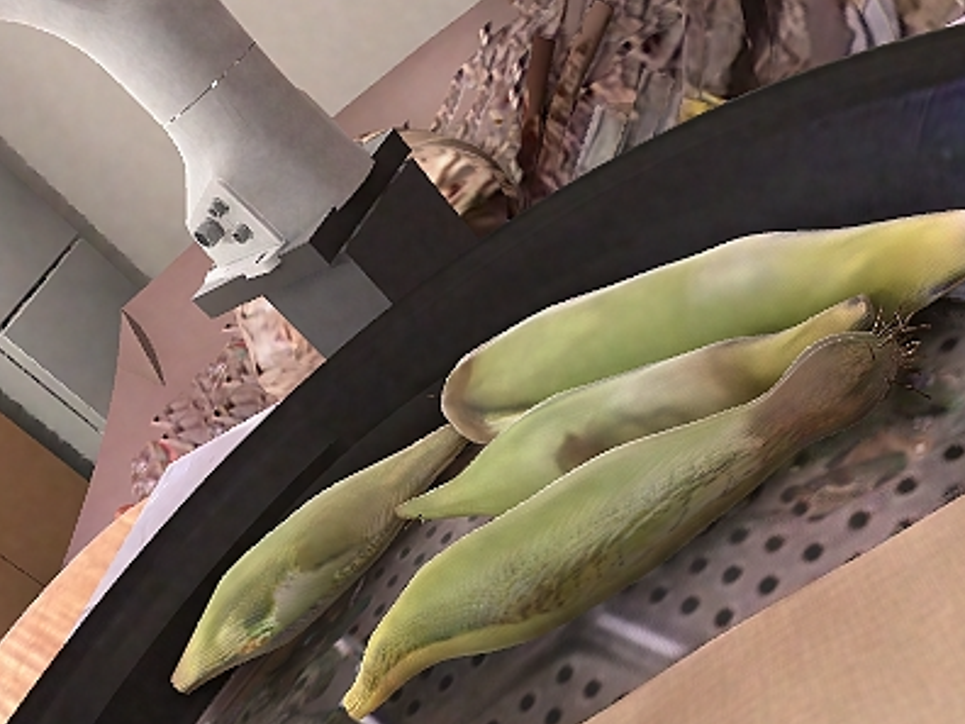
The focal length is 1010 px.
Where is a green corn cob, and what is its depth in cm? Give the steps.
Location: (298, 586)
Opposite edges: (283, 521), (347, 589)
Span in the image = sqrt((347 - 283)**2 + (589 - 521)**2) = 93 px
True span ~ 4.5 cm
Distance = focal length * true span / span in the image = 1010 * 4.5 / 93 = 48.9 cm
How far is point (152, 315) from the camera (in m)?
2.333
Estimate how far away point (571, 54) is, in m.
1.573
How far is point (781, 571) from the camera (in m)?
0.307
